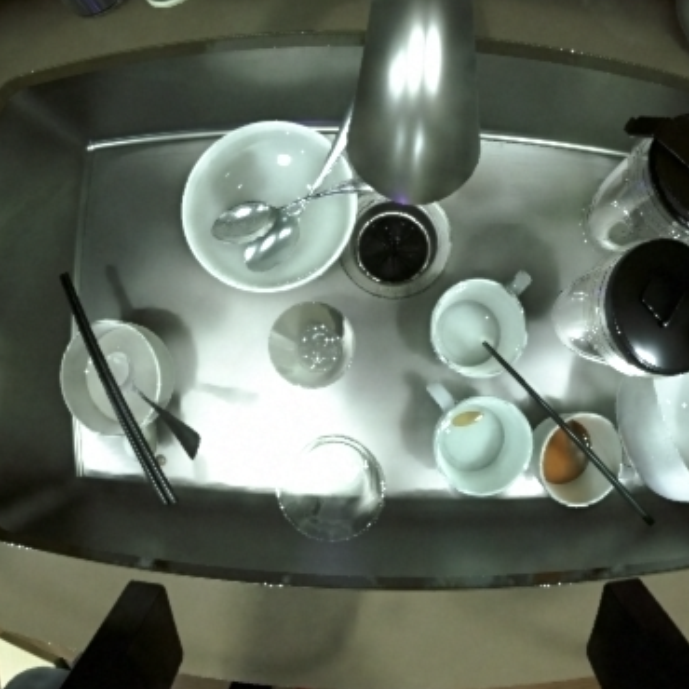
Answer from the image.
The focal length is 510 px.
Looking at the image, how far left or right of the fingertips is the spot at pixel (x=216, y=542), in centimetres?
left by 14.2 cm
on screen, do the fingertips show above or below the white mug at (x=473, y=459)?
below
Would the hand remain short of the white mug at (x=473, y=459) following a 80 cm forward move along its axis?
no
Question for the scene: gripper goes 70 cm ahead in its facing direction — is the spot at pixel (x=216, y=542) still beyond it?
no
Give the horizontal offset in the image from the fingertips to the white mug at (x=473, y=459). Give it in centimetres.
right by 9.5 cm
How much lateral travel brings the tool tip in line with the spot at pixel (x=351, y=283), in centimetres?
left by 2.9 cm
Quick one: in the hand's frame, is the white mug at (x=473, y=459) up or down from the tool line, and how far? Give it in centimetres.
down by 13.5 cm
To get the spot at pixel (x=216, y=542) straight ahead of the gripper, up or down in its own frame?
down
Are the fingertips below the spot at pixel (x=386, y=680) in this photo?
no
